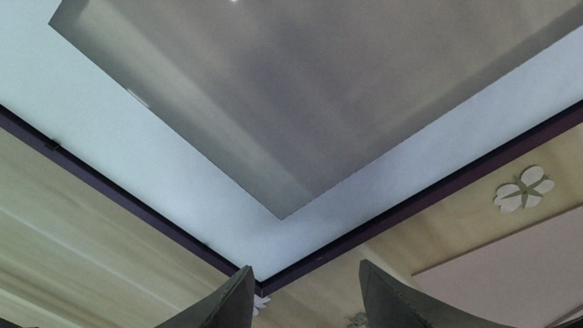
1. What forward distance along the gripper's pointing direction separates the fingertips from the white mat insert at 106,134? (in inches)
2.1 in.
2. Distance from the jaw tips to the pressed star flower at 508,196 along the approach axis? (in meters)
0.060 m.
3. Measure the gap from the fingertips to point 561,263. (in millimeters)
210 mm.
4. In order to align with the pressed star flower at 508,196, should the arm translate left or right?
Right.
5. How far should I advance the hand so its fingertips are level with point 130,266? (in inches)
2.6 in.
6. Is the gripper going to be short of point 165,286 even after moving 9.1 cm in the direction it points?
No.
